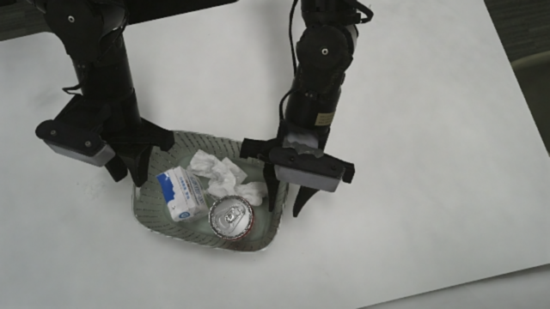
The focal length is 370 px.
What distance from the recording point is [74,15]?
1.170 ft

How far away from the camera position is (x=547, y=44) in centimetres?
148.4

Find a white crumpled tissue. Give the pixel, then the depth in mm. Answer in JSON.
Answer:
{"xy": [221, 188], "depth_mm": 575}

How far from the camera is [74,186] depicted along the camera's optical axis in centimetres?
62.6

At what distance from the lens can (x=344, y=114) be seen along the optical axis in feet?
2.12

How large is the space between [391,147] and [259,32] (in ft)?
1.04

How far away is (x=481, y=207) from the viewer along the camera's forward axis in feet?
1.99

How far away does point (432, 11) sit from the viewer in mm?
691

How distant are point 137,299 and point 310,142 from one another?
0.39 metres

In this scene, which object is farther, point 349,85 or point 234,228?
point 349,85

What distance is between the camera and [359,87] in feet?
2.16

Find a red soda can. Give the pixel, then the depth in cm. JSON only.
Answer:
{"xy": [225, 214], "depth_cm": 46.3}

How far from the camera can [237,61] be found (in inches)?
26.55

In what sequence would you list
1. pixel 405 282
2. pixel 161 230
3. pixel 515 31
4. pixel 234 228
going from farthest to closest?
pixel 515 31 → pixel 405 282 → pixel 161 230 → pixel 234 228

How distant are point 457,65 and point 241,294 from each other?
0.54 metres

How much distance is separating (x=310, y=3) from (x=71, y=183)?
0.50m

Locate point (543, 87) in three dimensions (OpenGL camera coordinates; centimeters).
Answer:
(79.6, 20.0, -110.5)

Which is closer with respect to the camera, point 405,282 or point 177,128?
point 405,282

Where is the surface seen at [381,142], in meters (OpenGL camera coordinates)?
(0.182, 0.020, -0.633)
